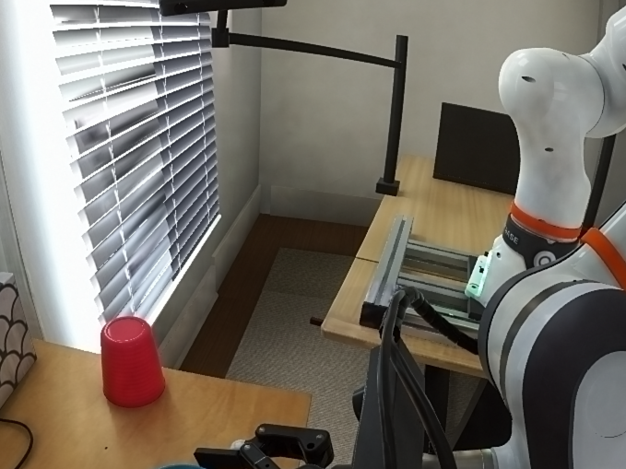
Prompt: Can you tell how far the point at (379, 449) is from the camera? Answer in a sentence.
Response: Seen from the camera, the point at (379, 449) lies at a depth of 18.3 cm.

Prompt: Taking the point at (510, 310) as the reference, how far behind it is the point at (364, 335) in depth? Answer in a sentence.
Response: Along the depth axis, the point at (364, 335) lies beyond the point at (510, 310) by 40.8 cm.

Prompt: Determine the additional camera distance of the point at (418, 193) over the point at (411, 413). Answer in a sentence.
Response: Compared with the point at (411, 413), the point at (418, 193) is farther from the lens by 107.6 cm.

